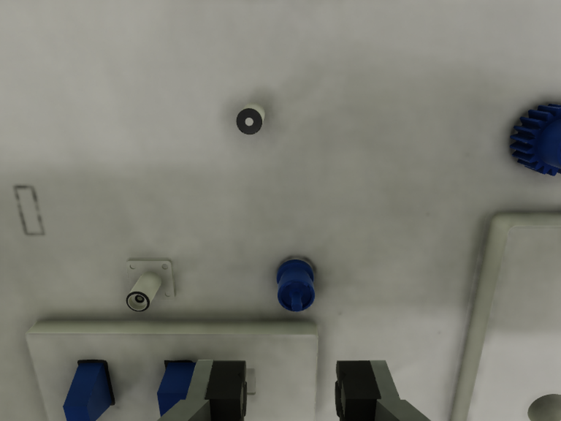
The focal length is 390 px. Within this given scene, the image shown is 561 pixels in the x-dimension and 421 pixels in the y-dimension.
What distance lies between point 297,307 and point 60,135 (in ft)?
0.333

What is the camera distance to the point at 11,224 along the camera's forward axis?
5.86 inches

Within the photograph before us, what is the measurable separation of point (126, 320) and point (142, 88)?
9.3 cm

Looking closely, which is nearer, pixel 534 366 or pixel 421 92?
pixel 421 92

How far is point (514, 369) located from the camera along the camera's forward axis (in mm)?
155

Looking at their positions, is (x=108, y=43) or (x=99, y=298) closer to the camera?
(x=108, y=43)

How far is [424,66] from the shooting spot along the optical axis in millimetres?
129

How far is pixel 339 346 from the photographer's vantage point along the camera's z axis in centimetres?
16.8

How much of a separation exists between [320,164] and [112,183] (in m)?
0.075

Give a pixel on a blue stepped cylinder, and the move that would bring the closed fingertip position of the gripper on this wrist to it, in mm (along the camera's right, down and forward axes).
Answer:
[302,282], offset (4, -26, 15)

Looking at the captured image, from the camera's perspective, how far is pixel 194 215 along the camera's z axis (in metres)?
0.147

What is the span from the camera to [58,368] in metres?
0.162

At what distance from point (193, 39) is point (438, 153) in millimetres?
91

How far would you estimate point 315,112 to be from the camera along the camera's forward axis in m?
0.134

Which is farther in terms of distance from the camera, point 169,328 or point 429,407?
point 429,407

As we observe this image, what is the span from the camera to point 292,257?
6.04 inches

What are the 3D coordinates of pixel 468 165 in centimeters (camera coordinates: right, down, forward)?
(6.7, -1.6, 14.0)

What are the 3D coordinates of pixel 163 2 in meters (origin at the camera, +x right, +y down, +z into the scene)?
(-0.036, -0.064, 0.123)
